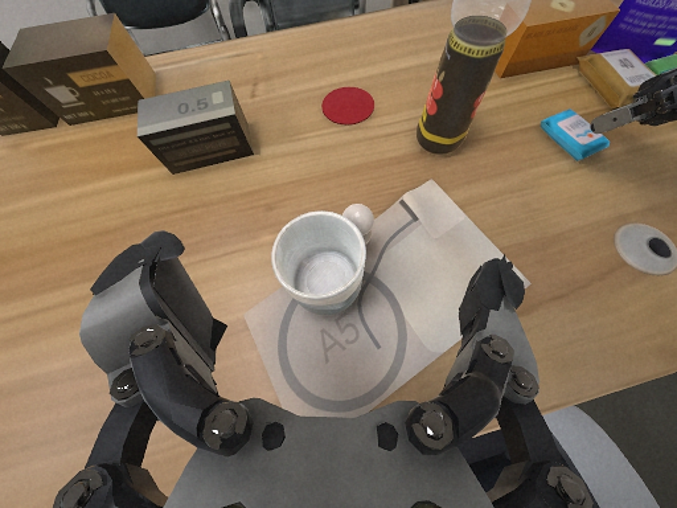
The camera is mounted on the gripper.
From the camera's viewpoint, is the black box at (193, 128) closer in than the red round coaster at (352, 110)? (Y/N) Y
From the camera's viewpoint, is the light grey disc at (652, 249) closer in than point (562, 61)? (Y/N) Y
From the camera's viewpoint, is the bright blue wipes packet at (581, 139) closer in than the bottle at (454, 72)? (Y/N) N
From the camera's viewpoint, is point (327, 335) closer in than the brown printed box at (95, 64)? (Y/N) Y
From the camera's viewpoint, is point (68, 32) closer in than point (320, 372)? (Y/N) N
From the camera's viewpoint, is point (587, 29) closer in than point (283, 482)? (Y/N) N
